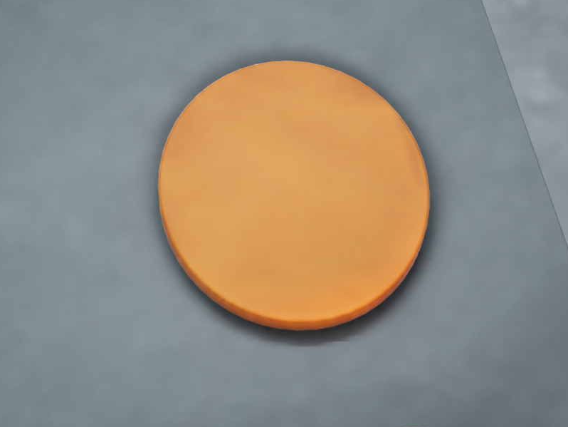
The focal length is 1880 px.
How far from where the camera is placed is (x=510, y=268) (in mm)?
470

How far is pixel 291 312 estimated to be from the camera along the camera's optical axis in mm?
455

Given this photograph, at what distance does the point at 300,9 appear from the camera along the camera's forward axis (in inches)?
19.33

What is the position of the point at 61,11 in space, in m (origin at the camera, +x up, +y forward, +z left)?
(0.052, 0.488, 0.058)

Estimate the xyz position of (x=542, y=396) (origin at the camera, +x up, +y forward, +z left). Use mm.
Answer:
(-45, 459, -63)

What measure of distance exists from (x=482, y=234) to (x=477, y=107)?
0.113ft

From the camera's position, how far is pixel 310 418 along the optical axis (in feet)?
1.494

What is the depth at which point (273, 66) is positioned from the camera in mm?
477

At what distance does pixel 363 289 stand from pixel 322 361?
0.066 feet

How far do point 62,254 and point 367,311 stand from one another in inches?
3.02

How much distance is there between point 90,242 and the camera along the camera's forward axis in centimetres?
46.8

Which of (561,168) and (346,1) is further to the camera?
(561,168)

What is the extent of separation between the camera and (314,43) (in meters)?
0.488

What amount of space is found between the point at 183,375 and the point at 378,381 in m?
0.047

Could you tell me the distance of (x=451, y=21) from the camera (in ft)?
1.613

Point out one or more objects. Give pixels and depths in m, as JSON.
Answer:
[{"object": "orange lid", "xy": [336, 212], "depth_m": 0.464}]

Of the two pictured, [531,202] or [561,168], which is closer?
[531,202]

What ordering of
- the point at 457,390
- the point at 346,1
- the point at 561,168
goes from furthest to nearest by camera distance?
1. the point at 561,168
2. the point at 346,1
3. the point at 457,390
